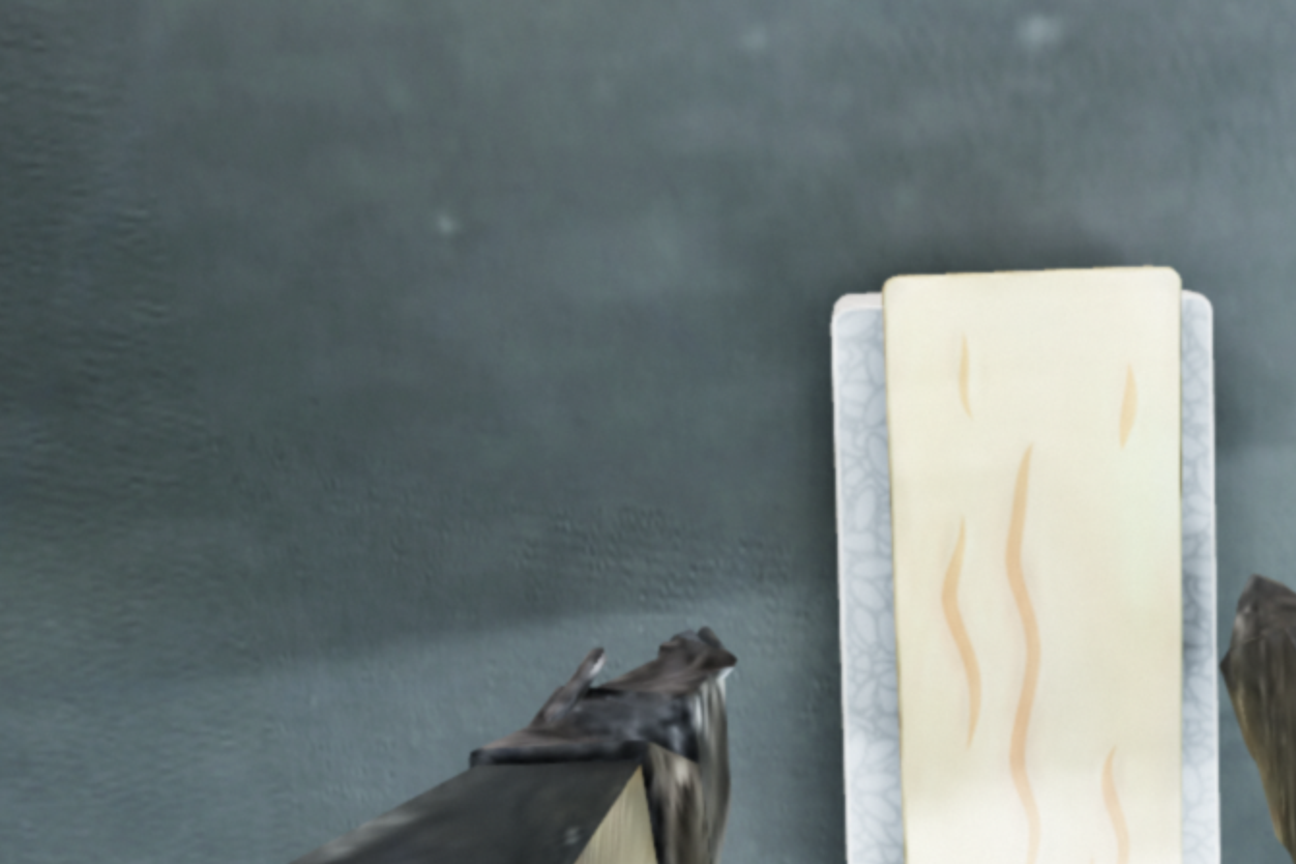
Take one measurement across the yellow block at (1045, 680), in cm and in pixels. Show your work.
Physical span ≈ 2.5 cm
Edges: (897, 686), (1181, 675)
Span in pixels = sqrt((1181 - 897)^2 + (686 - 675)^2) = 284 px
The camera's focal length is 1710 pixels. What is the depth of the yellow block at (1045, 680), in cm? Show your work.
Depth = focal length * physical span / span in pixels = 1710 * 2.5 / 284 = 15.1 cm
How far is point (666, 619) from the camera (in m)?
0.182
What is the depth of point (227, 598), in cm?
18.1
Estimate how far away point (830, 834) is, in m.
0.187
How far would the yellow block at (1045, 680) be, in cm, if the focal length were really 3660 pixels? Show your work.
Depth = focal length * physical span / span in pixels = 3660 * 2.5 / 284 = 32.2 cm
